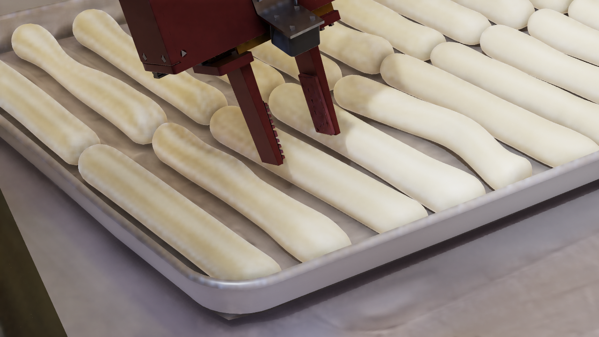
1. What is the depth value of the pale yellow dough stick at x=476, y=145?
926 mm.
2. What is the depth value of the spot at pixel x=24, y=162?
968 mm.
3. What is the depth value of the spot at pixel x=16, y=116?
1000 mm.
4. What is the depth value of the spot at pixel x=438, y=3?
1159 mm.
5. What is the depth value of the spot at pixel x=164, y=174?
940 mm.
6. What is the depth value of the spot at pixel x=261, y=23?
862 mm.
